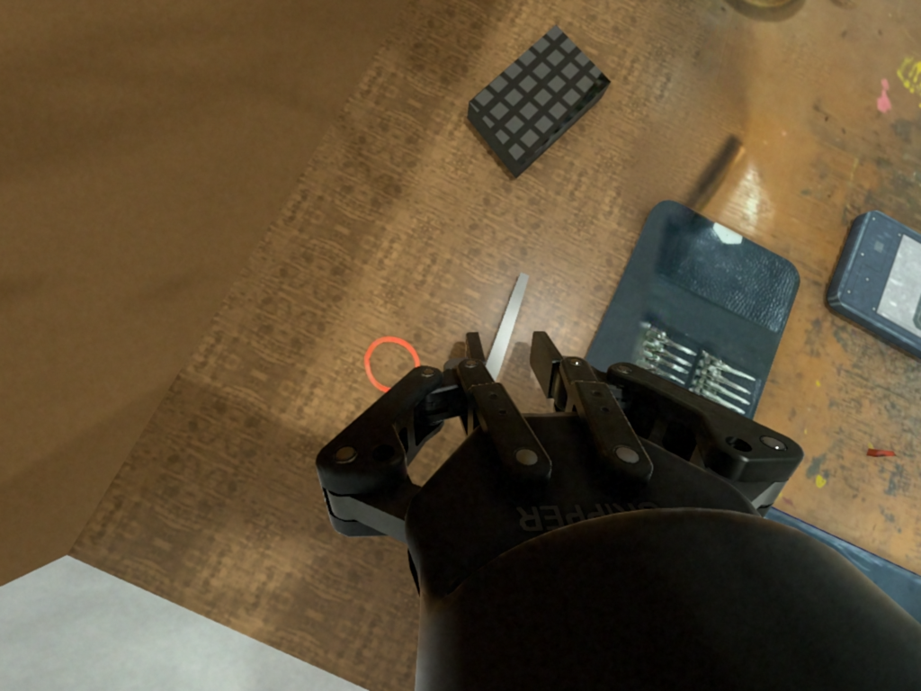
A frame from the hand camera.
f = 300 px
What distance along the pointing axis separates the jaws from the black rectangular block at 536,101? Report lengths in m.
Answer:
0.082m.
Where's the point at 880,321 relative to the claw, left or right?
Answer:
Right.
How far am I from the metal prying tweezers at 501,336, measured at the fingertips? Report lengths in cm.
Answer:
0.9cm.
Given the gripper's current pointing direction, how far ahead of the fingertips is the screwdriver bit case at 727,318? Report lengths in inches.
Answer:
0.8in.
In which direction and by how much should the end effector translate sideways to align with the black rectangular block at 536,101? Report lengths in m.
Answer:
0.027m right.
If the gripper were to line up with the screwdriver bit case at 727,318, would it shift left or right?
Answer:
Right.
